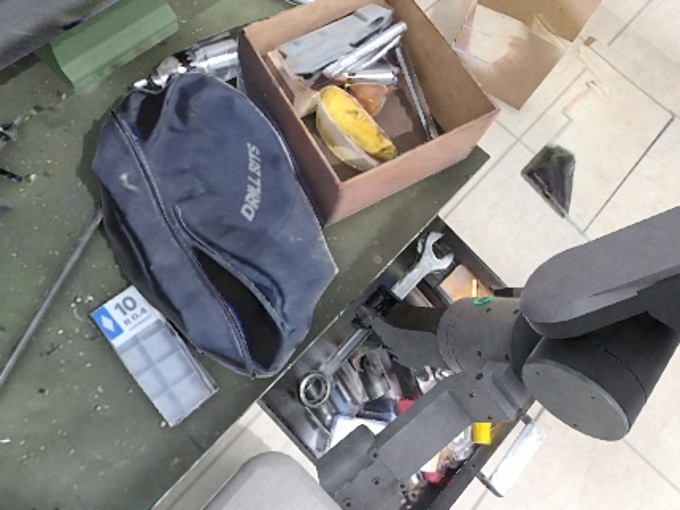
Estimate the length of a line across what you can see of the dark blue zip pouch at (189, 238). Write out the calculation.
Physical span ≈ 14.1 cm
Endpoints: (122, 268), (301, 188)
Span in pixels = √((301 − 122)² + (268 − 188)²) = 196 px
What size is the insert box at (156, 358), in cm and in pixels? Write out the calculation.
Physical span ≈ 9.7 cm
Endpoints: (111, 300), (196, 408)
Span in pixels = √((196 − 111)² + (408 − 300)²) = 137 px
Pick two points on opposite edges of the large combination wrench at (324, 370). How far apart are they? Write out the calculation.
Physical span ≈ 8.0 cm
Endpoints: (302, 404), (351, 332)
Span in pixels = √((351 − 302)² + (404 − 332)²) = 87 px
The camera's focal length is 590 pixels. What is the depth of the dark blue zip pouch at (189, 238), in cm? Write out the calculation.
Distance from the camera = focal length × physical span / span in pixels = 590 × 14.1 / 196 = 42.4 cm
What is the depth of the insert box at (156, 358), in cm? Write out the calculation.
Distance from the camera = focal length × physical span / span in pixels = 590 × 9.7 / 137 = 41.8 cm
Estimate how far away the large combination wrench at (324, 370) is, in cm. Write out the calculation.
Distance from the camera = focal length × physical span / span in pixels = 590 × 8.0 / 87 = 54.3 cm
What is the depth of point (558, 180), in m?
1.511
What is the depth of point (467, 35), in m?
1.448
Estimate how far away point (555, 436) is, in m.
1.251
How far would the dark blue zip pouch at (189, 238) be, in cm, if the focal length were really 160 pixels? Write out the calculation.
Distance from the camera = focal length × physical span / span in pixels = 160 × 14.1 / 196 = 11.5 cm
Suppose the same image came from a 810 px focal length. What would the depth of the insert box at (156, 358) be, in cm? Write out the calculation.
Distance from the camera = focal length × physical span / span in pixels = 810 × 9.7 / 137 = 57.4 cm
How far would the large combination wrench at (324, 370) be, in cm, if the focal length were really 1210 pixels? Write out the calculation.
Distance from the camera = focal length × physical span / span in pixels = 1210 × 8.0 / 87 = 111.3 cm
